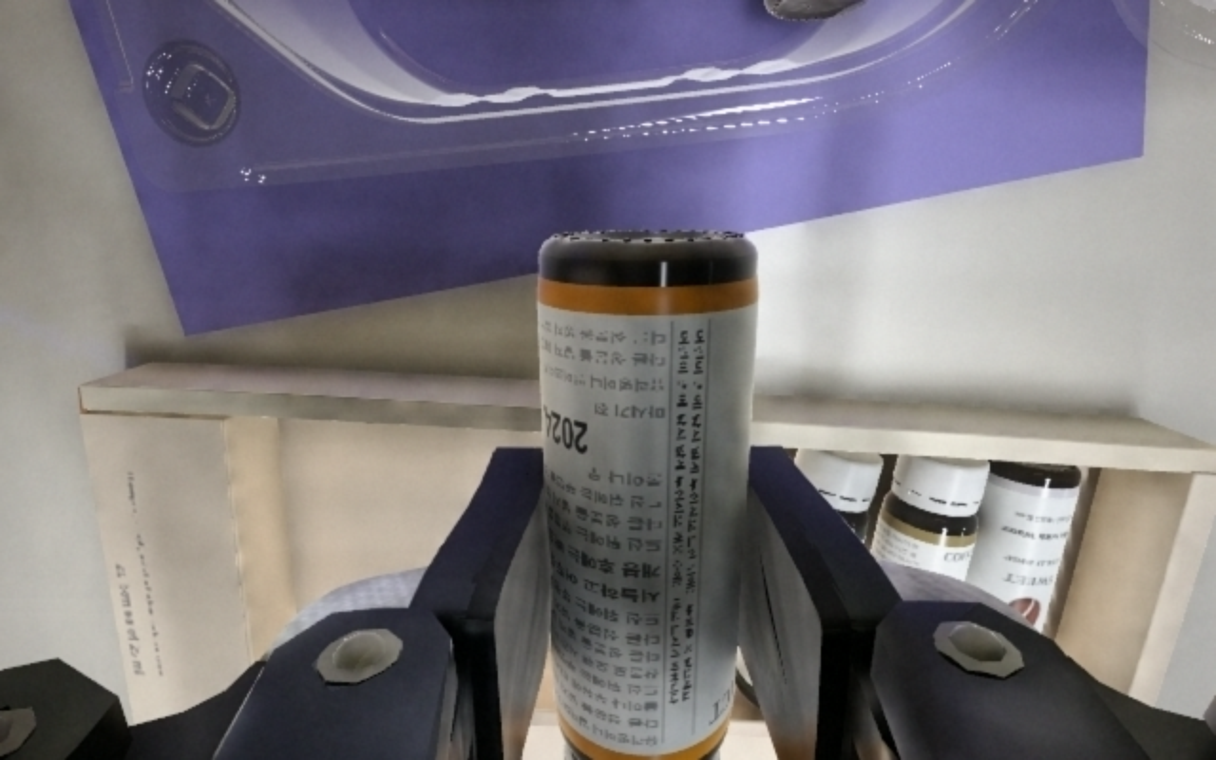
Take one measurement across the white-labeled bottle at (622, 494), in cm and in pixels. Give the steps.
Physical size ~ 2.2 cm
Edge pixels: (545, 494), (746, 494)
Apparent size = 746 - 545 = 201 px
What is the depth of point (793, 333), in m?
0.17
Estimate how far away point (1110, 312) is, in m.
0.17
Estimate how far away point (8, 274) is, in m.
0.17
